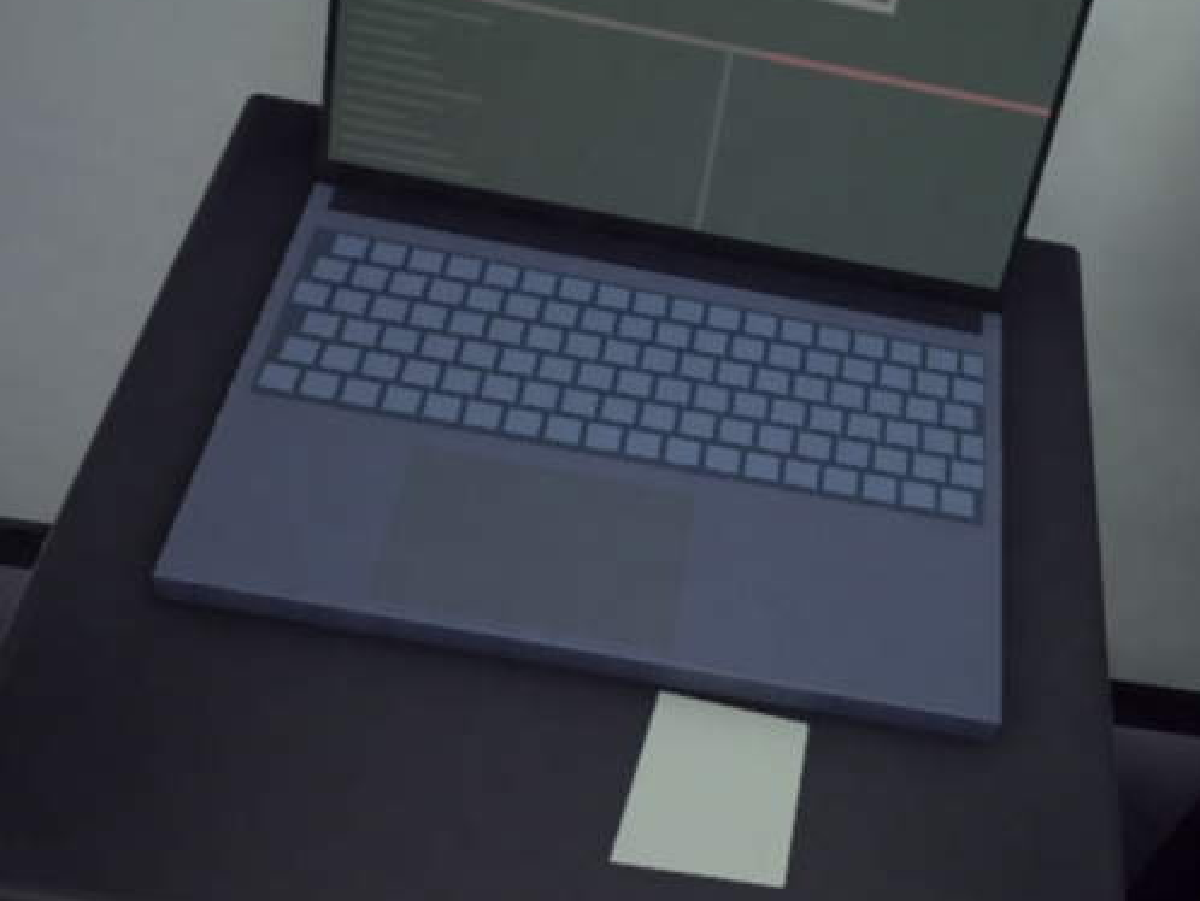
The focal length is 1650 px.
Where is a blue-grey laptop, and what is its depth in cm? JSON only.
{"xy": [779, 557], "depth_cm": 78.1}
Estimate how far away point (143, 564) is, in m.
0.739
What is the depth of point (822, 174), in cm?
87.9
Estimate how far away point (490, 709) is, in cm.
72.4
